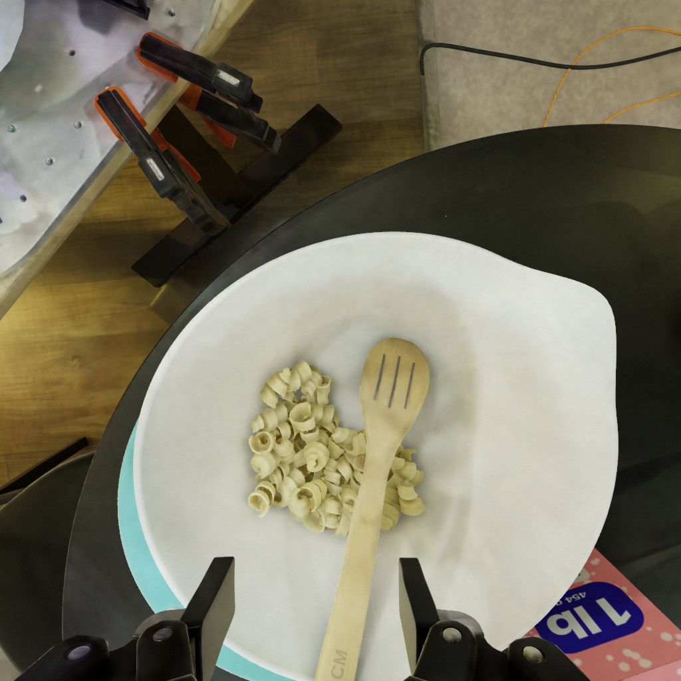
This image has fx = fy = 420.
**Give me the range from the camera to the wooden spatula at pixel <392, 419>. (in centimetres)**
35.4 centimetres.

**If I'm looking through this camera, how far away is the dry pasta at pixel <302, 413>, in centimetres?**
38.2 centimetres.

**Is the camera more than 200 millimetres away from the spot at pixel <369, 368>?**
Yes.

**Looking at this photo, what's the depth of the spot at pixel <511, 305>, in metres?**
0.275 metres.

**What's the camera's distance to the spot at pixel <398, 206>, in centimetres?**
39.2 centimetres.

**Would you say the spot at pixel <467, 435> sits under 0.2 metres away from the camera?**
No.

